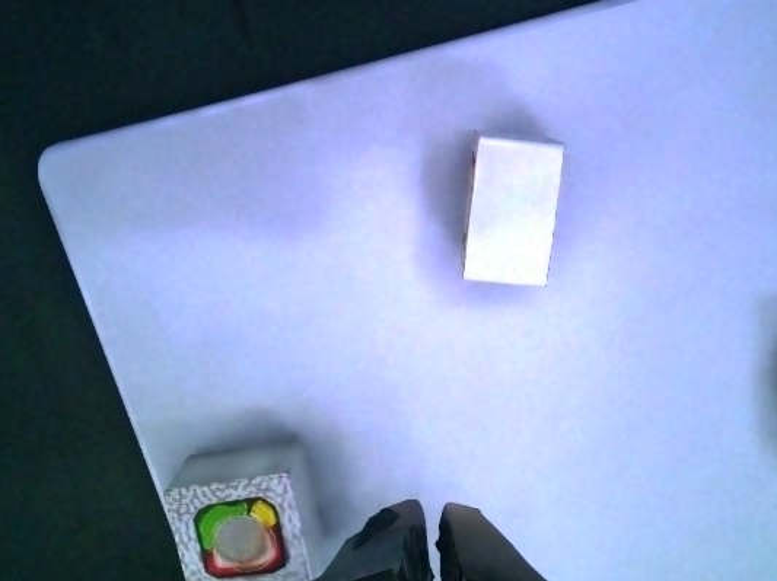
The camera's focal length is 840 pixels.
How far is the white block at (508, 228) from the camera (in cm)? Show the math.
Actual size: about 3.6 cm
Opposite edges: (502, 283), (519, 134)
Apparent size = sqrt((519 - 502)^2 + (283 - 134)^2) = 150 px
Distance = focal length * actual size / apparent size = 840 * 3.6 / 150 = 20.2 cm
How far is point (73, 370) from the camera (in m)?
0.259
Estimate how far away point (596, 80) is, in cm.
23.0
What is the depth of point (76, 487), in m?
0.269
